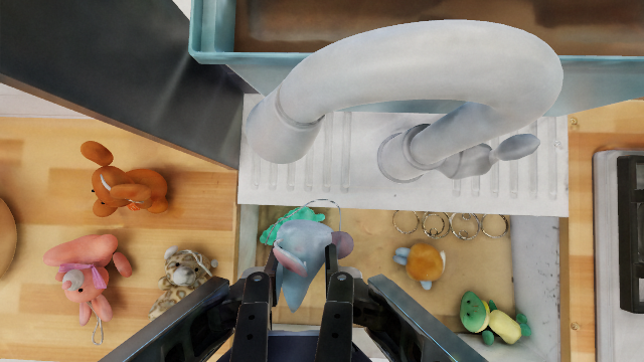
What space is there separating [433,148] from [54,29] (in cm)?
17.5

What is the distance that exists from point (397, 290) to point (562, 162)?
10.08 inches

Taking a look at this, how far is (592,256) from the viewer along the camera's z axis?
0.875ft

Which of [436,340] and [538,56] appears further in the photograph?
[436,340]

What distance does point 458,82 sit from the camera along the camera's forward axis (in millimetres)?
68

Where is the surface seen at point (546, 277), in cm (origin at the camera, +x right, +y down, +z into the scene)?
(23.4, 10.0, 29.2)

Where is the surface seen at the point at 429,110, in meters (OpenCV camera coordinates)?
(0.083, -0.055, 0.218)

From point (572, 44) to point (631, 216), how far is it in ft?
0.679

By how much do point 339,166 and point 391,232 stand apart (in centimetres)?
14.5

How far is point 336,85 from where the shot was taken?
7.5 cm

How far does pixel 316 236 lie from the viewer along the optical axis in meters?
0.167

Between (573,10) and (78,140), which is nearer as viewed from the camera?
(573,10)

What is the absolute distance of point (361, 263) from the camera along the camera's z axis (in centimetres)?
36.6

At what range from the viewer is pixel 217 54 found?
0.120m

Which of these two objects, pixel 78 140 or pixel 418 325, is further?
pixel 78 140

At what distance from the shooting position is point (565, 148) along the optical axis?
10.76 inches

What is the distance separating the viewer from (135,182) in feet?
0.825
